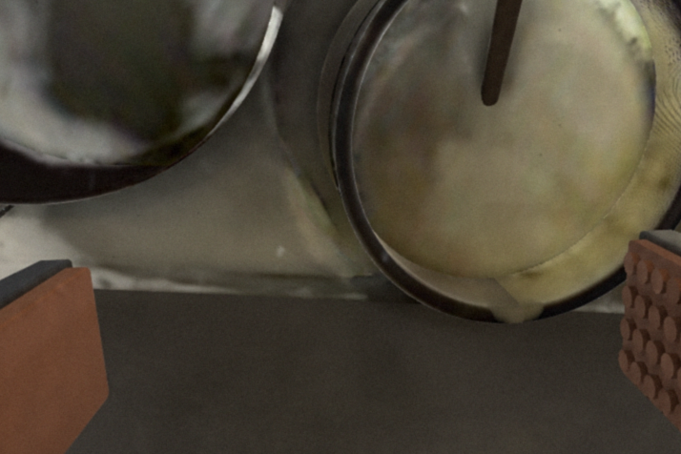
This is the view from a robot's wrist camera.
What is the Euclidean distance from the gripper fingertips to the spot at pixel x=36, y=104?

328 mm

